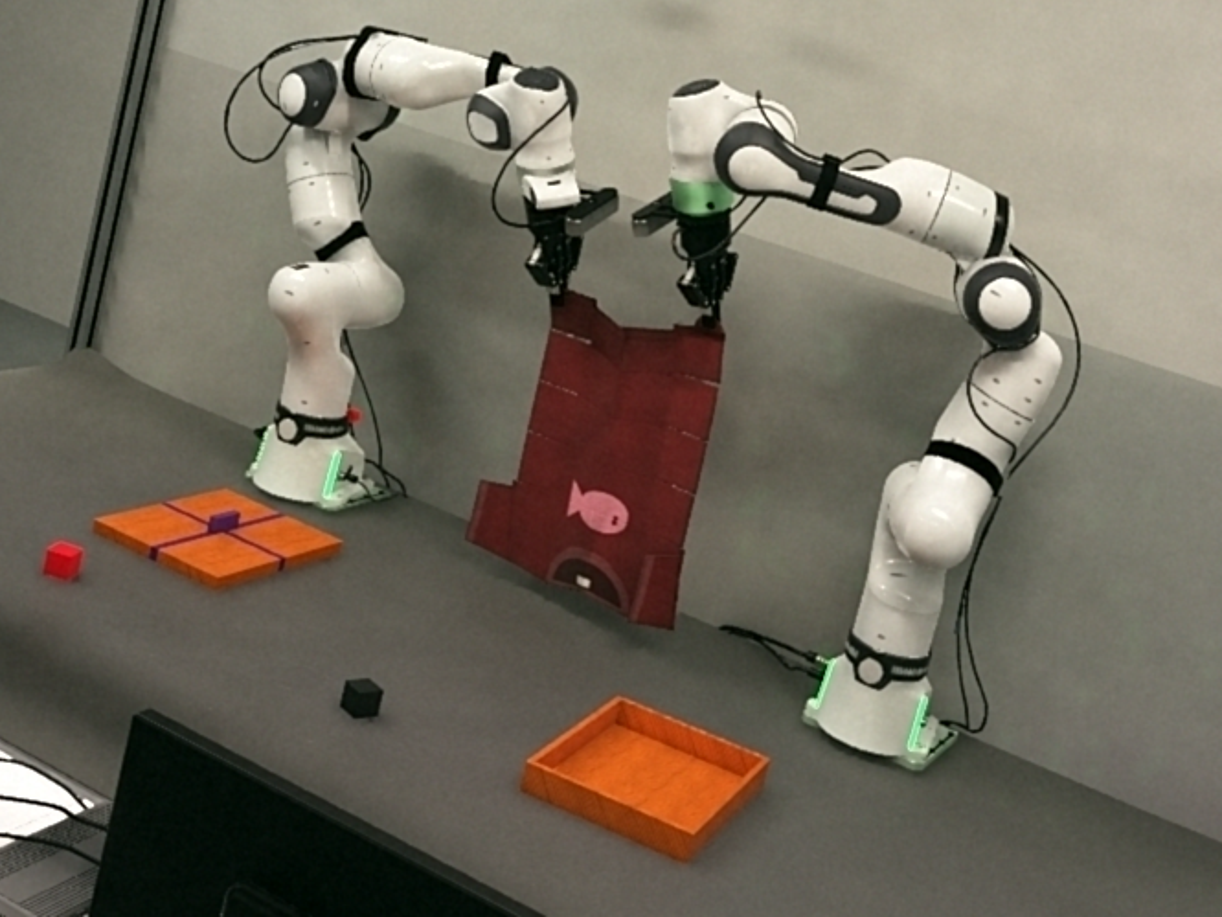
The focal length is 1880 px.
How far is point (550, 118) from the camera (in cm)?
270.6
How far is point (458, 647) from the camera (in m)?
2.671
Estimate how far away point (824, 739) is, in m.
2.674
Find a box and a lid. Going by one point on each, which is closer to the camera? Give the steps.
Box: pixel (601, 769), depth ≈ 238.9 cm
Lid: pixel (204, 544), depth ≈ 276.0 cm
Comparison: 238.9 < 276.0
Answer: box
